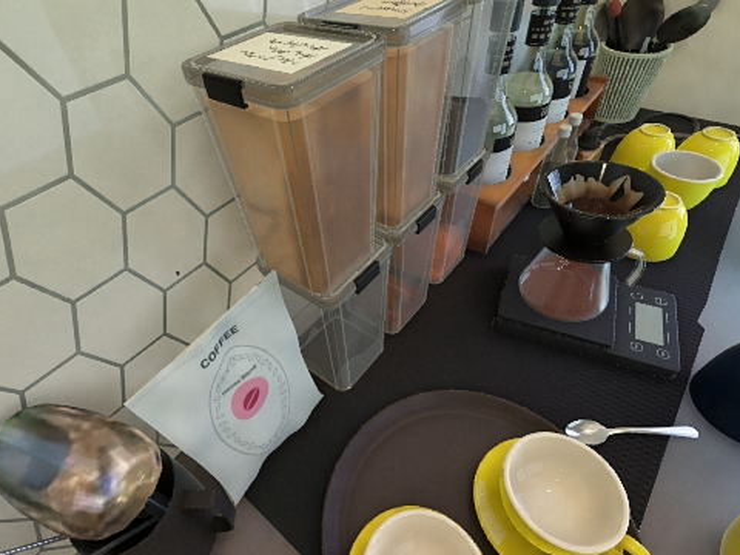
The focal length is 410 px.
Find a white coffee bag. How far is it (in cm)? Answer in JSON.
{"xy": [225, 378], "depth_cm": 36.0}
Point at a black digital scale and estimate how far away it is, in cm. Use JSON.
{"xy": [640, 319], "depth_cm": 51.1}
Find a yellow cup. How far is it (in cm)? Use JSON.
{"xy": [551, 491], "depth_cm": 38.8}
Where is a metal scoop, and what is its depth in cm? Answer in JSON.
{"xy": [63, 454], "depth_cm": 32.5}
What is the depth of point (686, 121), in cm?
86.3
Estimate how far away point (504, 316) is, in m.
0.525
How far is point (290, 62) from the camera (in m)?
0.263
